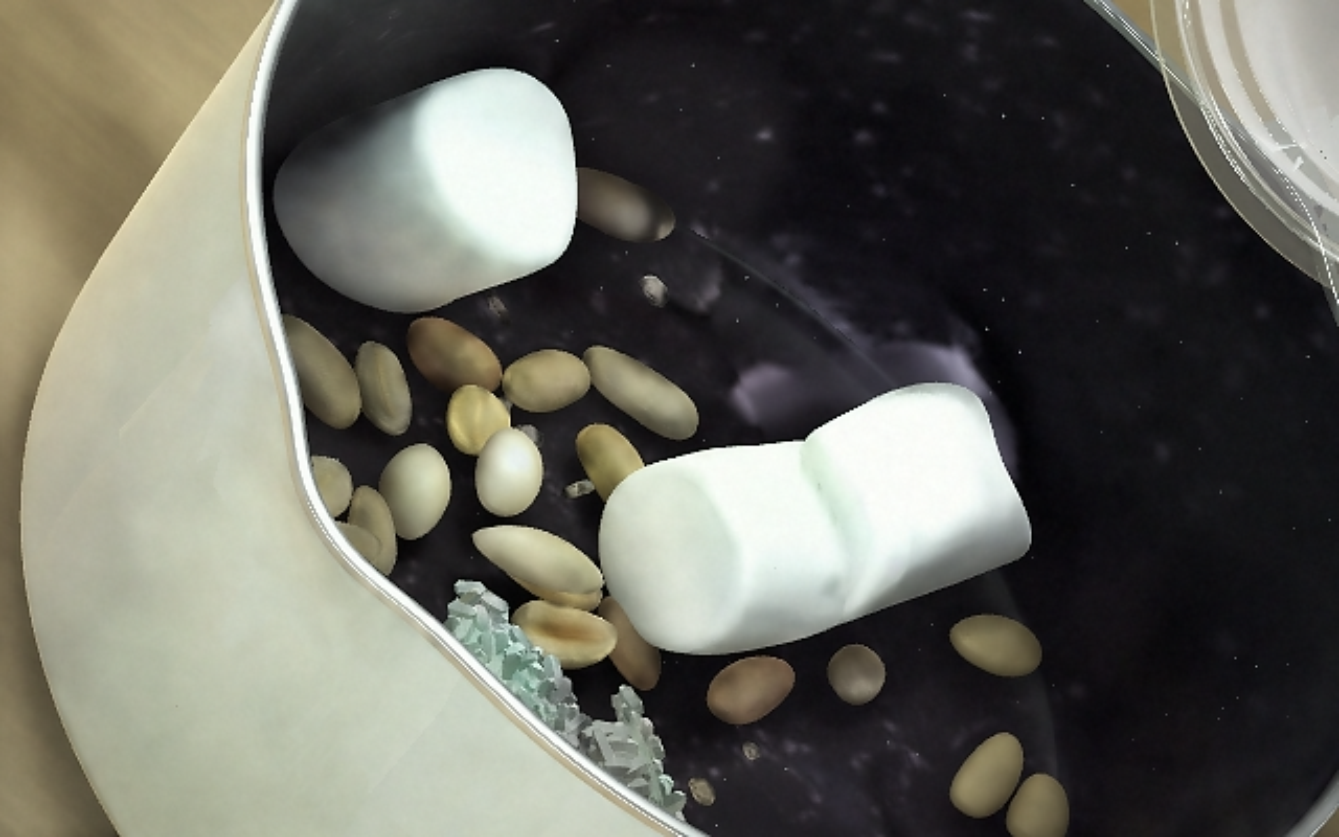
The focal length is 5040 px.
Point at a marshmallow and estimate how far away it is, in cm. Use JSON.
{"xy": [729, 519], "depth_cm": 65.9}
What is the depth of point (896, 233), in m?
0.71
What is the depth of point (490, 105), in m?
0.67
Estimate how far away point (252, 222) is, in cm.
58.0
